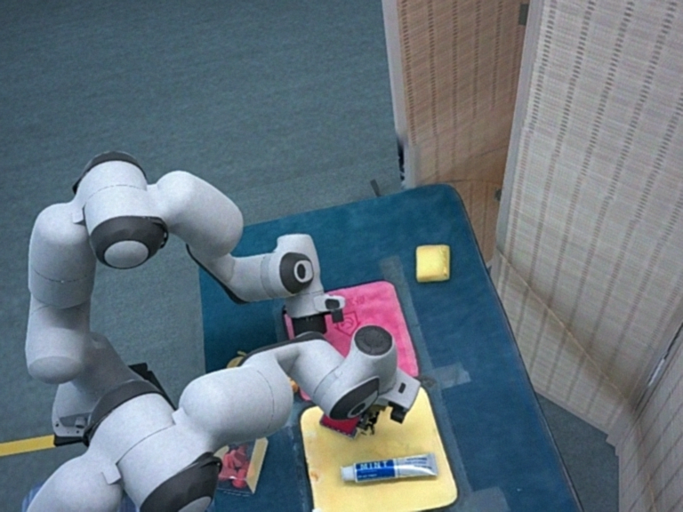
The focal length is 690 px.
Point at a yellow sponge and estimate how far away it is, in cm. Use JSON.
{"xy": [430, 262], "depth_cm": 173.1}
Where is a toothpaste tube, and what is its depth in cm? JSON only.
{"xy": [374, 468], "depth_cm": 141.0}
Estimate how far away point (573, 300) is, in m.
1.81
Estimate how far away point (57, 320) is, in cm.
128.4
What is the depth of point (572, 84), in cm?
135.9
